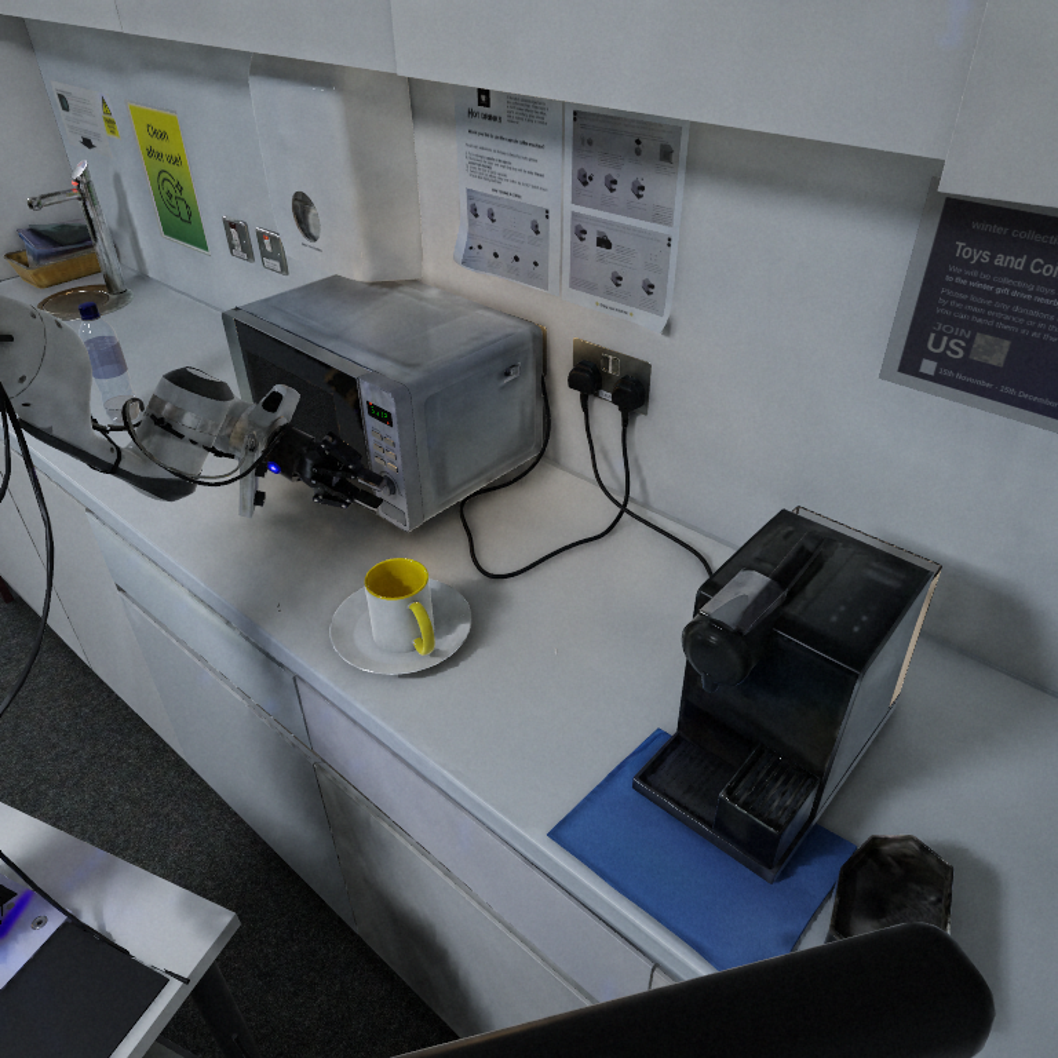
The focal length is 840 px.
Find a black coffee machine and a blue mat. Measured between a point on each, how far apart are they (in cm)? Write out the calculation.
Black coffee machine: pixel (747, 718), depth ≈ 88.2 cm
Blue mat: pixel (608, 835), depth ≈ 88.4 cm
Gap in the image plane ≈ 19.1 cm
Depth gap = 88.4 − 88.2 = 0.2 cm
Total distance = √(gap in the image plane² + depth gap²) = √(19.1² + 0.2²) = 19.1 cm
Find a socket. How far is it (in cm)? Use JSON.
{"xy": [644, 372], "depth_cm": 123.7}
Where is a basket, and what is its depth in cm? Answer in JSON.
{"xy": [29, 274], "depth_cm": 211.0}
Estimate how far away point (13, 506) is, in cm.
184.5
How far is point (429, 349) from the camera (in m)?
1.25
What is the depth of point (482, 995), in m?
1.25
